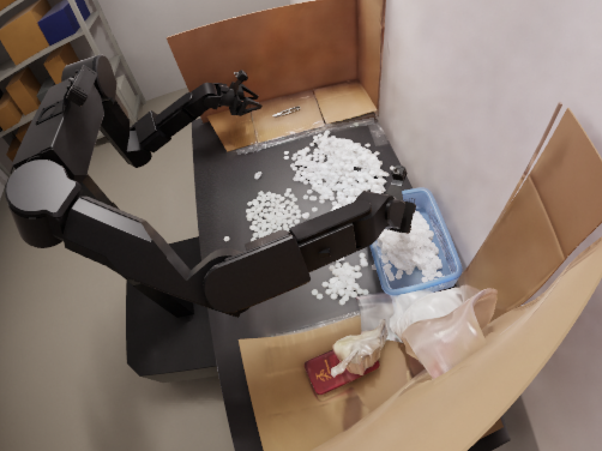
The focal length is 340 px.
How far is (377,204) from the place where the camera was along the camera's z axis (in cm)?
61.3

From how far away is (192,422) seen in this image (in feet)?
4.36

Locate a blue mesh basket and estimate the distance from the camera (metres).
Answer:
[398,286], 0.801 metres

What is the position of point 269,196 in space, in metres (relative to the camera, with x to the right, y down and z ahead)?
(-0.093, -0.085, 0.997)

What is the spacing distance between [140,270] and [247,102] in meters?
0.69

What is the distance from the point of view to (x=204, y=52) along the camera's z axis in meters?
0.96

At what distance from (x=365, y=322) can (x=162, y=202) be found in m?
1.65

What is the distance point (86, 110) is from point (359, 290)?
749mm

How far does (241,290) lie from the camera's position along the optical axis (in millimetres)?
519

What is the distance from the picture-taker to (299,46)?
1012 millimetres

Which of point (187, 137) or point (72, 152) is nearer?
point (72, 152)

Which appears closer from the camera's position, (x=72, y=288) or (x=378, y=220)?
(x=378, y=220)

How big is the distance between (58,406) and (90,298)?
67.4 cm

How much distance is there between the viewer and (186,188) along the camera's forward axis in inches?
80.58

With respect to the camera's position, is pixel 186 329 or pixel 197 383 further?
pixel 197 383

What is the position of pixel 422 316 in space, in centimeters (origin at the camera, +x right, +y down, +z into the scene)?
(23.4, 17.8, 62.3)

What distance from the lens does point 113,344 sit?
155.7cm

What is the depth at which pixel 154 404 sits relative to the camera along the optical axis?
1.38 m
